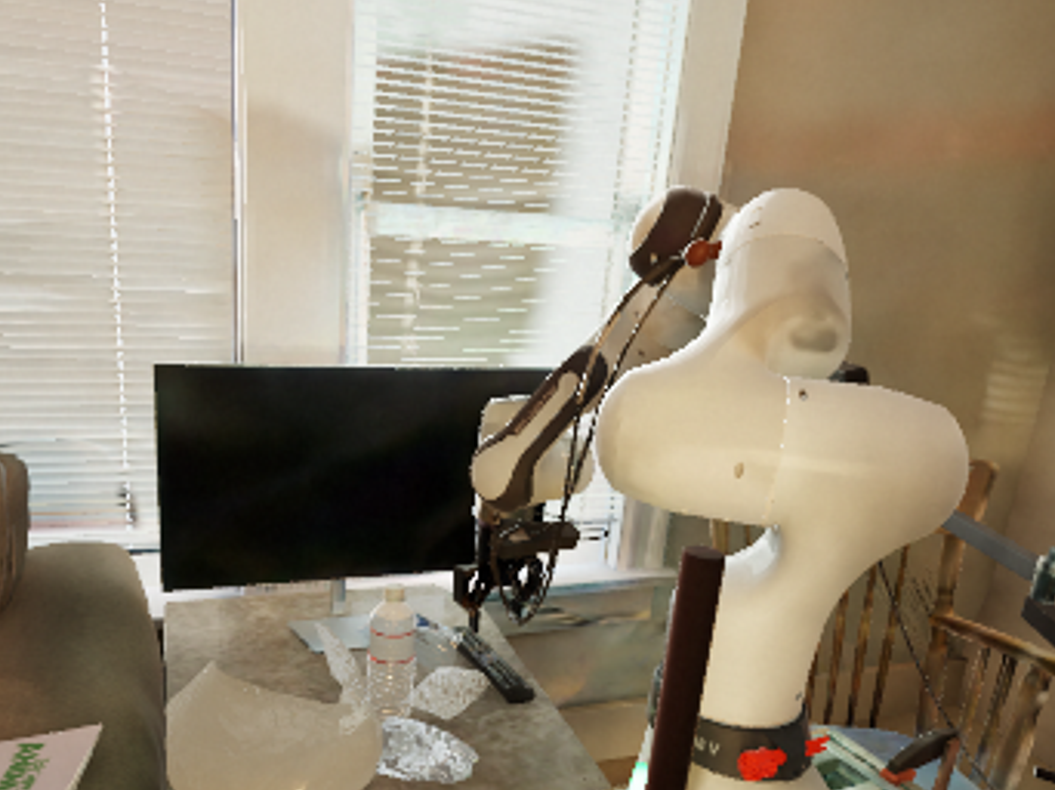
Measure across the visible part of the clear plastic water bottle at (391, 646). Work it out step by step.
Actual size ~ 17.4 cm
Endpoints: (391, 602), (391, 725)
Size in the image = 725 - 602 = 123 px
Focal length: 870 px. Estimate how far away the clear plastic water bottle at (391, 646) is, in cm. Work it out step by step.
Distance = focal length * actual size / size in the image = 870 * 17.4 / 123 = 123.1 cm
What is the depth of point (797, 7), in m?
1.678
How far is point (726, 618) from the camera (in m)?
0.619
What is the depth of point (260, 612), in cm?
148.4
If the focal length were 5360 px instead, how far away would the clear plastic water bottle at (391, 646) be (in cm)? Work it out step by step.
Distance = focal length * actual size / size in the image = 5360 * 17.4 / 123 = 758.2 cm
